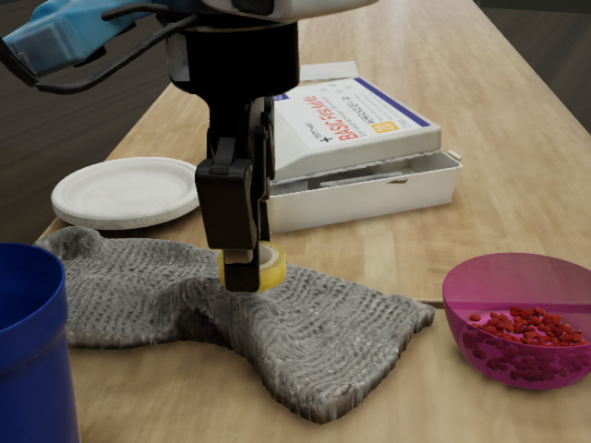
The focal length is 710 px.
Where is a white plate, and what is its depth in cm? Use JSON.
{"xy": [103, 207], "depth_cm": 70.6}
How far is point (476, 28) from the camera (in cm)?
148.5
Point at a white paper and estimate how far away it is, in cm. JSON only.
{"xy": [323, 68], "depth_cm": 120.7}
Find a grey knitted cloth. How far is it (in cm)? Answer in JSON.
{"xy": [152, 293], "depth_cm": 54.8}
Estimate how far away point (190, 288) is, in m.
0.501
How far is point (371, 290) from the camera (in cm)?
54.7
